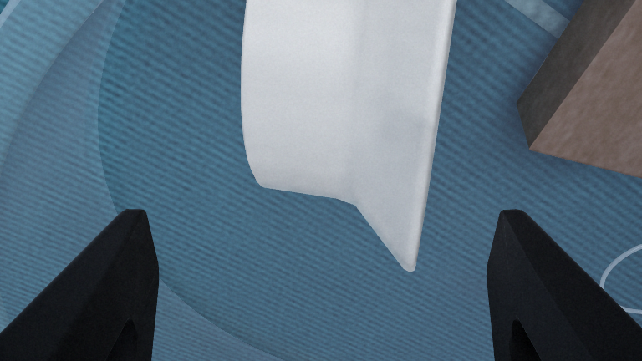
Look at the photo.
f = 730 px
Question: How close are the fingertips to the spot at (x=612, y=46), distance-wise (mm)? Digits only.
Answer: 62

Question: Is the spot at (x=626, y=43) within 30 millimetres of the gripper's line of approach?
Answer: nope

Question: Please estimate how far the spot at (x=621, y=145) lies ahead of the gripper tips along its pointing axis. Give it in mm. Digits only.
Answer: 37

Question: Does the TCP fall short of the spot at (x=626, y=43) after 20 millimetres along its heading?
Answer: yep

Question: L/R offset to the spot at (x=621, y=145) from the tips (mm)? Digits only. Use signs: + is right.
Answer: +58

